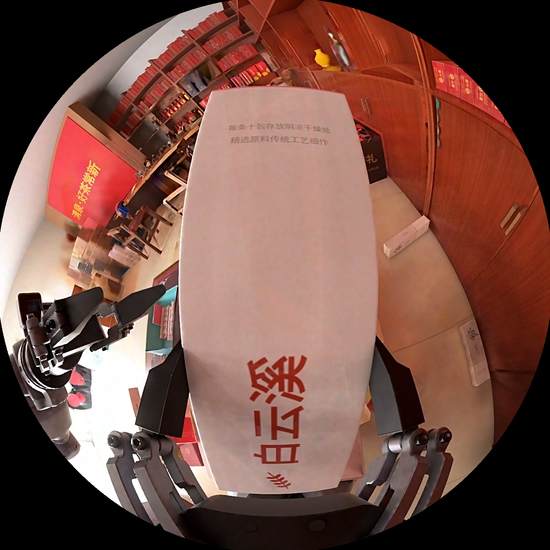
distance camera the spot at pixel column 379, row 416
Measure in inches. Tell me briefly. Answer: Roughly 2.4 inches from the viewpoint.
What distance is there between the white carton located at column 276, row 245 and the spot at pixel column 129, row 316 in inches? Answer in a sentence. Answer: It comes to 5.5 inches.
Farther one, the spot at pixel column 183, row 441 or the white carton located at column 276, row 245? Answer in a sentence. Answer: The spot at pixel column 183, row 441 is the more distant one.
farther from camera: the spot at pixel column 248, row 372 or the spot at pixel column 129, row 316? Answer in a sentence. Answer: The spot at pixel column 129, row 316 is more distant.
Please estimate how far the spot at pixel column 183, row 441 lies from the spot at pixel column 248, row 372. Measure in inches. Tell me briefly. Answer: Around 21.7 inches, point to point.
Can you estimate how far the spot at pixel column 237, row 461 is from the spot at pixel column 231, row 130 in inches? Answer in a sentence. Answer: The distance is about 7.3 inches.
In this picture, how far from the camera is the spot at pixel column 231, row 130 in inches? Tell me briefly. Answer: Close to 3.1 inches.
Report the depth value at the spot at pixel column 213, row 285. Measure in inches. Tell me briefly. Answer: Approximately 3.0 inches.
